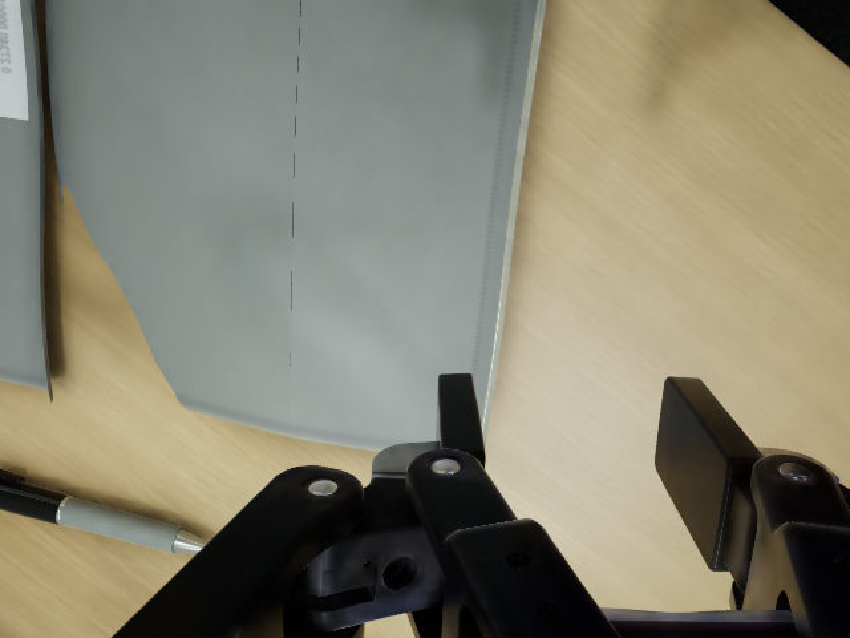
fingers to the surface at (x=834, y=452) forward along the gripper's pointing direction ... 9.2 cm
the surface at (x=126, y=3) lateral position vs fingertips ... 12.6 cm left
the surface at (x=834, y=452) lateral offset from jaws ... 11.3 cm right
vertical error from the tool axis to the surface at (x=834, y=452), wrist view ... 6.0 cm down
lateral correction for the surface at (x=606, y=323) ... right
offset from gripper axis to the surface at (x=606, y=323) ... 3.5 cm right, 1.8 cm down
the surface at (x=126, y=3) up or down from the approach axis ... up
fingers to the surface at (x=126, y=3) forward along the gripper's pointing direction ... 13.2 cm
